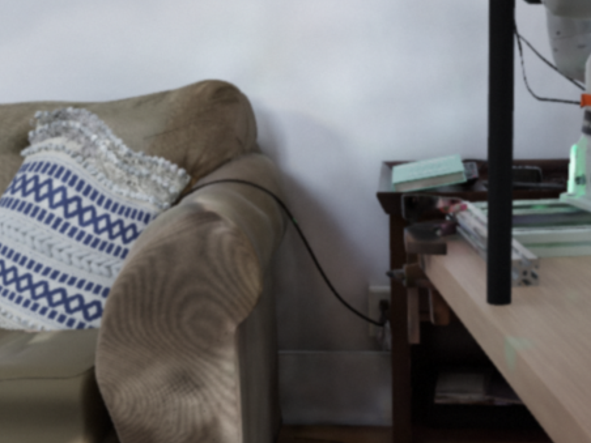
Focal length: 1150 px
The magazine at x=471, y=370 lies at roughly 2.75 m from the camera.
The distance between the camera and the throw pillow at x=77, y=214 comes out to 2.39 m.
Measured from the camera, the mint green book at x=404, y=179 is 2.54 m away.
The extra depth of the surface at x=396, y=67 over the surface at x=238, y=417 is 0.78 m.
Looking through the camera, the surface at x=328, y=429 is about 2.95 m away.
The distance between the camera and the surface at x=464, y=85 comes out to 2.79 m.
